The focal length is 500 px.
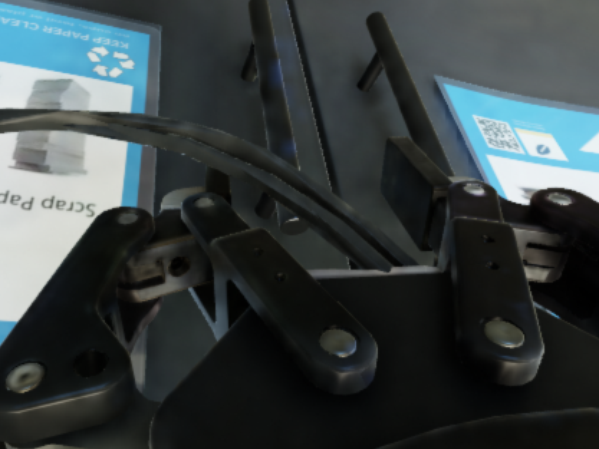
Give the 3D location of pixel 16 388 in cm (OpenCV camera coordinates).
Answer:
(-4.4, 2.4, 7.3)

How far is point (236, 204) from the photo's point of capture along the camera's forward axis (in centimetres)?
23.1

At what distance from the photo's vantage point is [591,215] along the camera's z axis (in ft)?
0.41

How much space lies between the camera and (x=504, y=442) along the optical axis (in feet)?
0.15

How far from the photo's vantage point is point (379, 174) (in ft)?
0.92

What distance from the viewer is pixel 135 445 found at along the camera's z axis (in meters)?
0.08

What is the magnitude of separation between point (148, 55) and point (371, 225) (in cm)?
19.5

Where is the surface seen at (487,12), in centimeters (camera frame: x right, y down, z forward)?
(15.8, -19.3, 46.1)

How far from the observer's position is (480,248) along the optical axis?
105 millimetres

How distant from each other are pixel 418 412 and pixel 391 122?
0.25m

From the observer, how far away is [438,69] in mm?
369

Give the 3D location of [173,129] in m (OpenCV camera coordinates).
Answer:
(-0.034, -0.025, 0.123)

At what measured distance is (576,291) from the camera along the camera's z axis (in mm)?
139

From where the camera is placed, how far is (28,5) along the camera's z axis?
0.803 feet
